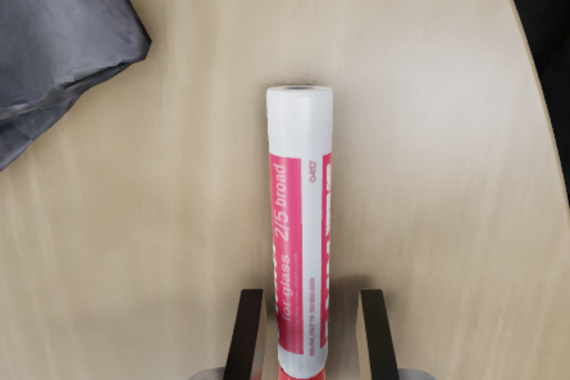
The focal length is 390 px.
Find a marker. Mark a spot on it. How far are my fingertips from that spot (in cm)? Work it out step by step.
Where the fingertips would meet: pixel (312, 309), depth ~ 13.3 cm
Marker: pixel (293, 277), depth ~ 11.4 cm
Forward = object depth - fingertip depth = 11.4 - 13.3 = -1.9 cm
Right of the fingertips ~ -0.5 cm
Down from the fingertips ~ -1.6 cm
Total distance = sqrt(forward**2 + right**2 + down**2) = sqrt((-1.9)**2 + (-0.5)**2 + (-1.6)**2) = 2.5 cm
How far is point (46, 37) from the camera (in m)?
0.100
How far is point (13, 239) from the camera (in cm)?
13.0
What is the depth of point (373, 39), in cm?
11.3
